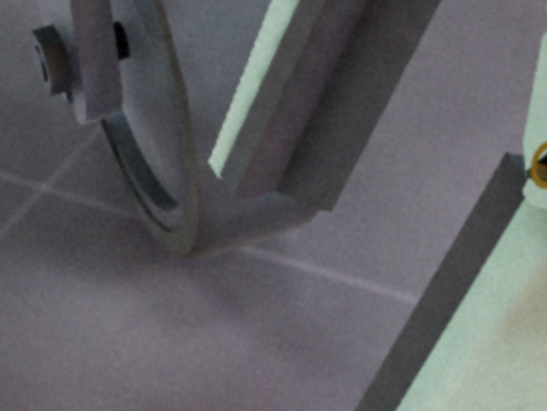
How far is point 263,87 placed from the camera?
253 mm

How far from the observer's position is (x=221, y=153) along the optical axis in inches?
10.31

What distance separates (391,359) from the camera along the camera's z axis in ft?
0.687

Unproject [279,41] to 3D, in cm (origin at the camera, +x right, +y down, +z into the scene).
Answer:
(0.1, -2.9, 25.0)

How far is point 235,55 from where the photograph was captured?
0.381 m

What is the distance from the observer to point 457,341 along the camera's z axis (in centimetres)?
19.5

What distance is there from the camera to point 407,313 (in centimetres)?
46.3

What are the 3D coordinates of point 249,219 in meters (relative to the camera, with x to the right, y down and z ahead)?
(-0.007, 0.004, 0.416)

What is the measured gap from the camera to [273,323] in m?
0.462

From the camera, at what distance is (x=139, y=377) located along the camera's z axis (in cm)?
44.6

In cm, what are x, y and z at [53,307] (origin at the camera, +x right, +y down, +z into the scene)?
(-7.4, 3.4, 47.2)

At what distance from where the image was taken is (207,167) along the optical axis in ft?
1.290

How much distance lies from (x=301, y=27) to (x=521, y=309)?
0.247 feet
